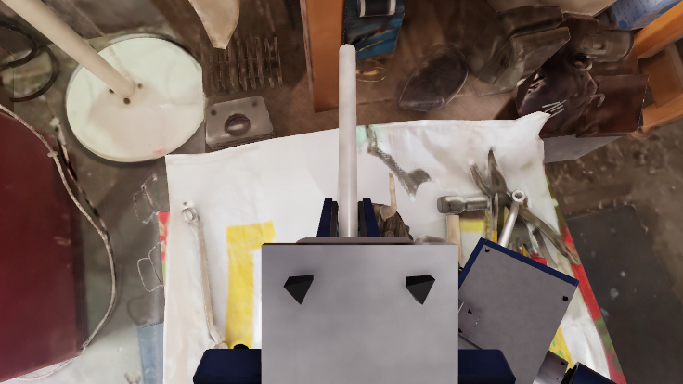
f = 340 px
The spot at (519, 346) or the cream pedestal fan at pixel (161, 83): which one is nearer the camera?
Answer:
The spot at (519, 346).
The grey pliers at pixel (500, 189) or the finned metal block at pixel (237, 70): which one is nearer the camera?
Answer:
The grey pliers.
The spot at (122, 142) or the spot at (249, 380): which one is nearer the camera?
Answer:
The spot at (249, 380).
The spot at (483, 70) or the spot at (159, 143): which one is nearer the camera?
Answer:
The spot at (483, 70).
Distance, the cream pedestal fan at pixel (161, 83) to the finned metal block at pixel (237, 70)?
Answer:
334 mm.
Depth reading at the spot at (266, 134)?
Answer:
653 mm.
